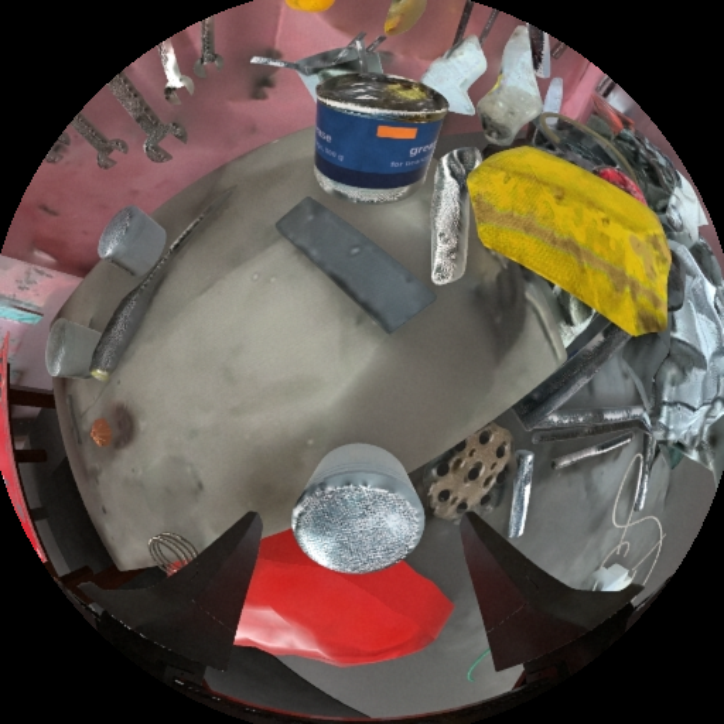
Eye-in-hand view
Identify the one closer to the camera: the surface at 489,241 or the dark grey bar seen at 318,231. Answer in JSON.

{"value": "surface at 489,241"}

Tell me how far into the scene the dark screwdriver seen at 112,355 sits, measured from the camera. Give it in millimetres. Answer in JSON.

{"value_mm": 160}

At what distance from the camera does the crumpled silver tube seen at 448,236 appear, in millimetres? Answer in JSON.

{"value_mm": 166}

